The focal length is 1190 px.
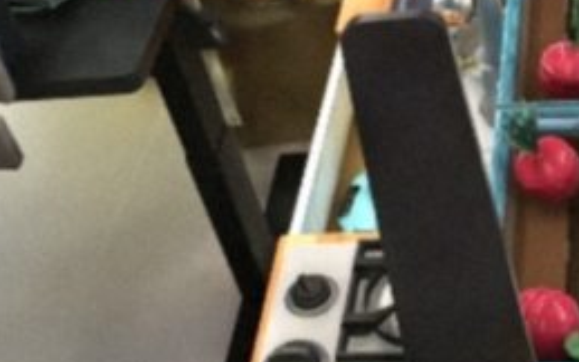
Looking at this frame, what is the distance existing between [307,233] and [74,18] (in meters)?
0.349

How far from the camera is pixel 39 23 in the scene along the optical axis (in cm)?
130.2

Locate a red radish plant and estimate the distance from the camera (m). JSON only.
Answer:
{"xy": [562, 320], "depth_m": 0.809}

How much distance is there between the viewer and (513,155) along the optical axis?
38.25 inches

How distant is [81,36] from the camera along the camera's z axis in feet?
4.142

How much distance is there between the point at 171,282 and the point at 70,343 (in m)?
0.186

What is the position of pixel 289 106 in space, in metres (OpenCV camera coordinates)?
(0.000, -0.131, 2.080)

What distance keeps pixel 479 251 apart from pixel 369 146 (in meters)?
0.089

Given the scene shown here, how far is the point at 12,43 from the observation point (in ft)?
4.120

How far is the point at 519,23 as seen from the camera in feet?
3.574

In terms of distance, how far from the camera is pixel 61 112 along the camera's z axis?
2.401 m

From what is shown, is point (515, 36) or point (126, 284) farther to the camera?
point (126, 284)

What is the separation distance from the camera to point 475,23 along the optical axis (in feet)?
4.286

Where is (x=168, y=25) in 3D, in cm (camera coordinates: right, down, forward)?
(-13.0, -16.7, 128.1)

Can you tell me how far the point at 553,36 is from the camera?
1101mm

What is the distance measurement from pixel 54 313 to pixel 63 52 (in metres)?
0.838

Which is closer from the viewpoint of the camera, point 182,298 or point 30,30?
point 30,30

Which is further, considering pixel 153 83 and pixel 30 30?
pixel 153 83
